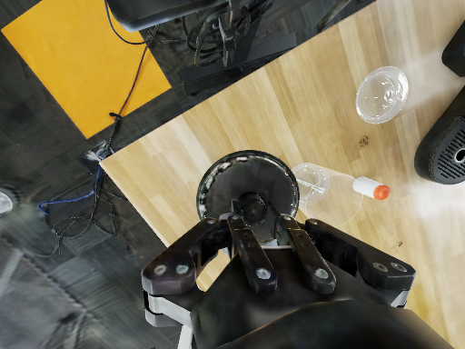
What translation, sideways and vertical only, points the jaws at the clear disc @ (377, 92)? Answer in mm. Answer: Right 238 mm / up 152 mm.
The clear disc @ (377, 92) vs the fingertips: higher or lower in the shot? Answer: Higher.
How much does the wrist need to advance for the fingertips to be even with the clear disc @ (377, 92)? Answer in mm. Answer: Roughly 127 mm.
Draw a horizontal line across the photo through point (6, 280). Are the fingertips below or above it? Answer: Above.
